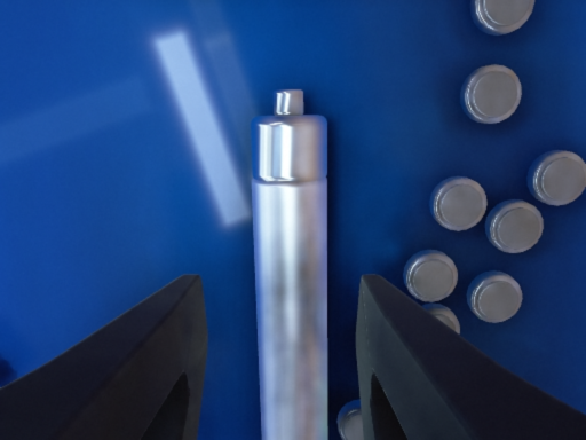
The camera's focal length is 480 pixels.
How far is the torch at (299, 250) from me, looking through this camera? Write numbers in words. Seventy-seven millimetres.
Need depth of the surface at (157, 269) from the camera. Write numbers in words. Ninety-one millimetres.
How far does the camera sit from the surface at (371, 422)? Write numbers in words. Sixty-four millimetres.
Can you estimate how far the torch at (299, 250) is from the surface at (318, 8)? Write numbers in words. Forty millimetres.
